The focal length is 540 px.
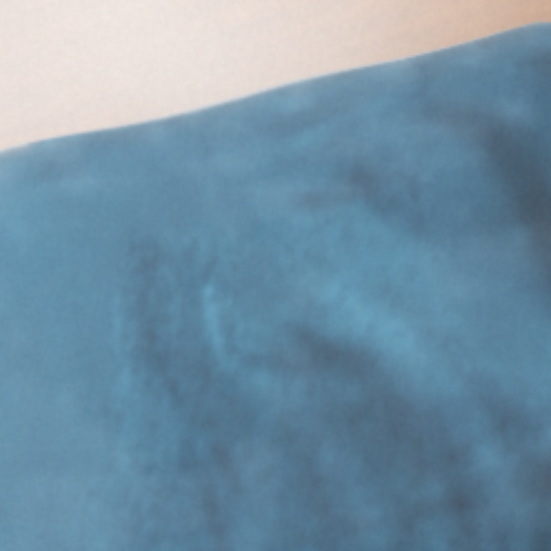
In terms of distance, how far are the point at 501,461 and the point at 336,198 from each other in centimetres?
5.2

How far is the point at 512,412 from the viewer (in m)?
0.09

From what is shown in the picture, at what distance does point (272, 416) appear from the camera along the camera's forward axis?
89mm

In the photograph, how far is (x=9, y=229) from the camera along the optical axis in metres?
0.10

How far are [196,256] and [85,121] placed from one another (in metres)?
0.08

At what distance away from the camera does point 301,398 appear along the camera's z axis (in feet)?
0.29

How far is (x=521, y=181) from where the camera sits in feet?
0.33

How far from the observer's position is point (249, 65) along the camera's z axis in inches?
6.36

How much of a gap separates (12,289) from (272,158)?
0.05m

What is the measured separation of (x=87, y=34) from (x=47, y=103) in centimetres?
2.2

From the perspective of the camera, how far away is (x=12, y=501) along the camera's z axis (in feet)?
0.26

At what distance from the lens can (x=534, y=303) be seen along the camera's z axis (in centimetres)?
9.3

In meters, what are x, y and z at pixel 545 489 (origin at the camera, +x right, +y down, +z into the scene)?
(0.043, 0.035, 0.086)

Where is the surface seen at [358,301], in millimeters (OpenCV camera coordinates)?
(14, 5, 93)

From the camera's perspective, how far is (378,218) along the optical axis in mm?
97

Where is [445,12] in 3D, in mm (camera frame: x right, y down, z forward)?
(45, -69, 172)
